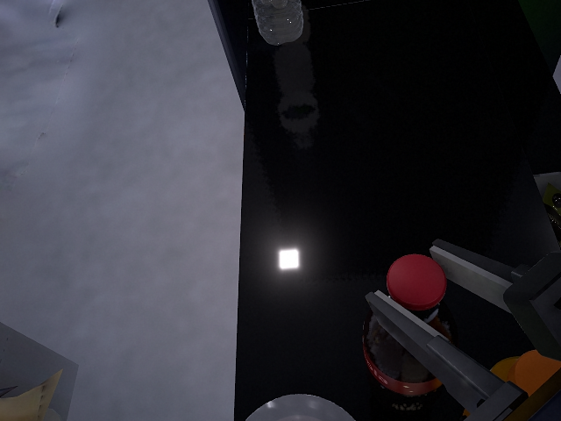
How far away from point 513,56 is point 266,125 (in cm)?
82.7

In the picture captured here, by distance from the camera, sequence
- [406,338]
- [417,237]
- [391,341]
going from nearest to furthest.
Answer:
[406,338], [391,341], [417,237]

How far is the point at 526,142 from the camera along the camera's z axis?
1014mm

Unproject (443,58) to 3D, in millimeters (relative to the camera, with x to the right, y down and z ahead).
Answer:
(207, -194, 620)

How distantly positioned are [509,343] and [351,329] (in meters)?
0.136

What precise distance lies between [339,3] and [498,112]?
299 mm

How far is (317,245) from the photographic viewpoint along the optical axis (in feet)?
1.656

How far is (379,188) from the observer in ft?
1.738

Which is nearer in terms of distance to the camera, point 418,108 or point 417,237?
point 417,237

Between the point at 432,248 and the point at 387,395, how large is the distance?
0.140m

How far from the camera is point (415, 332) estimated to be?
19.9 cm

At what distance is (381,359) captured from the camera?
0.911 feet

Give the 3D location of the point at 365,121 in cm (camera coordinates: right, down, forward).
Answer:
(10.3, -10.7, 58.5)

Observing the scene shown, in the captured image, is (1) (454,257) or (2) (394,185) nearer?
(1) (454,257)

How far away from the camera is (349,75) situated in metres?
0.633

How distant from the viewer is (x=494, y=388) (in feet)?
0.517

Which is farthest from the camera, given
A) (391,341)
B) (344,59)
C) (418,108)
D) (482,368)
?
(344,59)

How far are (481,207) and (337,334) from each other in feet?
0.648

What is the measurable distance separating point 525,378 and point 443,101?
396mm

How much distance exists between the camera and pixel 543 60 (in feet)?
3.703

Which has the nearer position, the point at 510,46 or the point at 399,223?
the point at 399,223

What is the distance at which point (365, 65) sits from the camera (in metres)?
0.638

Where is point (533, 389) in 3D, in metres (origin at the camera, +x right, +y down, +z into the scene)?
(0.132, 0.094, 0.255)
